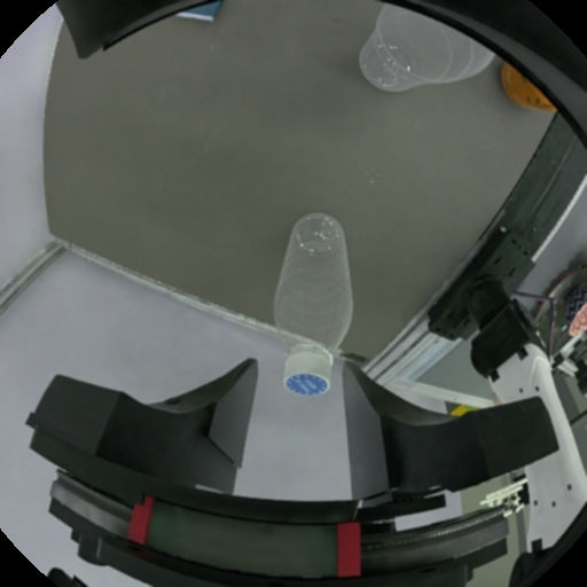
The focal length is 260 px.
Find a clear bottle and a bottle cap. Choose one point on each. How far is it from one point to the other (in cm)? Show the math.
Clear bottle: pixel (321, 274), depth ≈ 19.5 cm
Bottle cap: pixel (311, 372), depth ≈ 14.8 cm
Offset in the image plane ≈ 6.2 cm
Depth offset = 19.5 - 14.8 = 4.7 cm
Distance = sqrt(offset in the image plane^2 + depth offset^2) = sqrt(6.2^2 + 4.7^2) = 7.8 cm
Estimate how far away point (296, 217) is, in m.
0.31
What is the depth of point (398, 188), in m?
0.27
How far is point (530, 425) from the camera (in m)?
0.03
